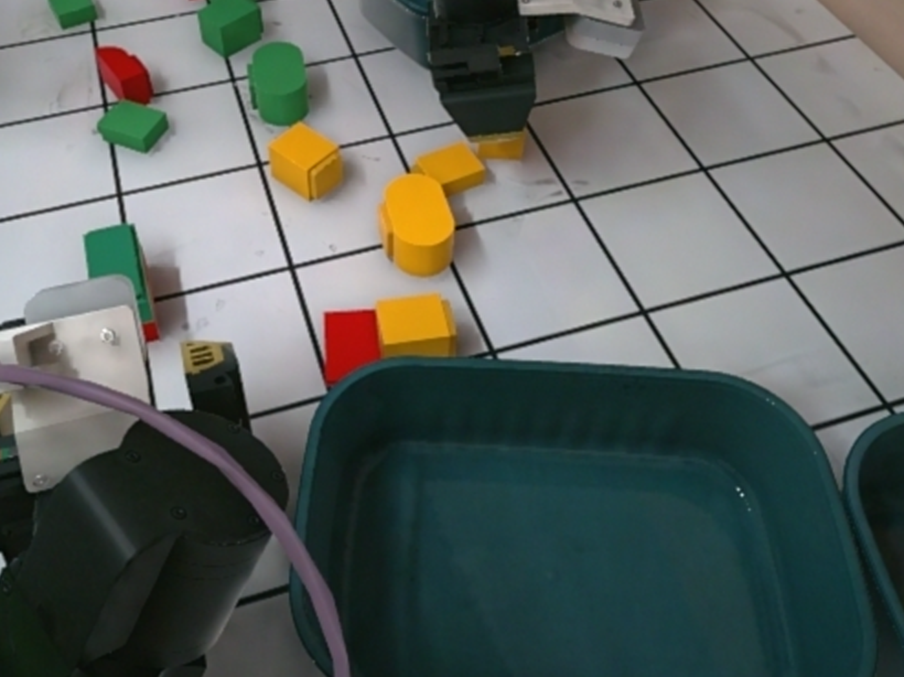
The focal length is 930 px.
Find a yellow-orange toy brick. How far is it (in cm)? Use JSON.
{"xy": [310, 176], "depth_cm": 62.5}
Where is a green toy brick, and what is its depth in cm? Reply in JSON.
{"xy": [216, 30], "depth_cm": 73.4}
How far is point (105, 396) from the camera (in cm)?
28.2
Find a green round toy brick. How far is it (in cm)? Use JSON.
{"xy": [279, 77], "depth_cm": 68.5}
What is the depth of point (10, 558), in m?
0.400
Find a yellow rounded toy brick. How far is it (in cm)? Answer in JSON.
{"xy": [421, 242], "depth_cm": 57.4}
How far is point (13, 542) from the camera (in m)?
0.398
